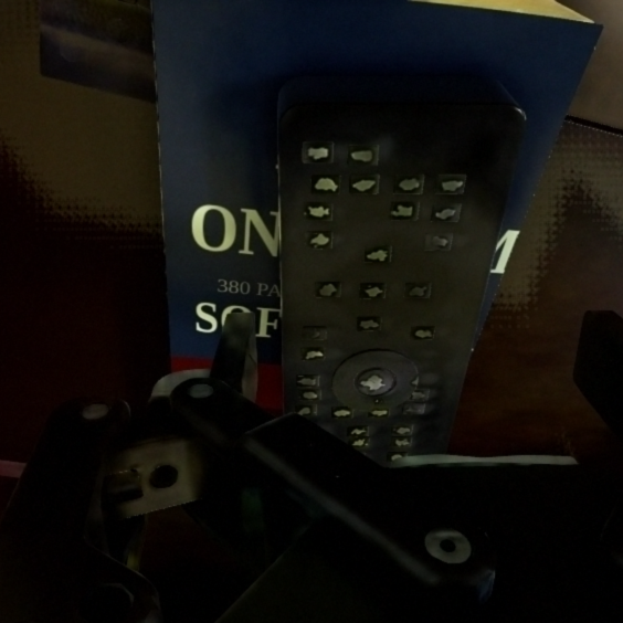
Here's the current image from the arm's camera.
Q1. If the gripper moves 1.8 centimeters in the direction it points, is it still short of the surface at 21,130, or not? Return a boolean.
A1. true

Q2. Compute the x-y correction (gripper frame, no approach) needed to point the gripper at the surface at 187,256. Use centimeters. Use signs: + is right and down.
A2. (-6.6, -1.4)

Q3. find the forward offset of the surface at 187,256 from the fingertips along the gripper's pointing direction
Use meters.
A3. 0.022

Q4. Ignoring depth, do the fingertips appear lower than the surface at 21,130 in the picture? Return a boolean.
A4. true

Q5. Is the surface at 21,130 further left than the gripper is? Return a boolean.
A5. true

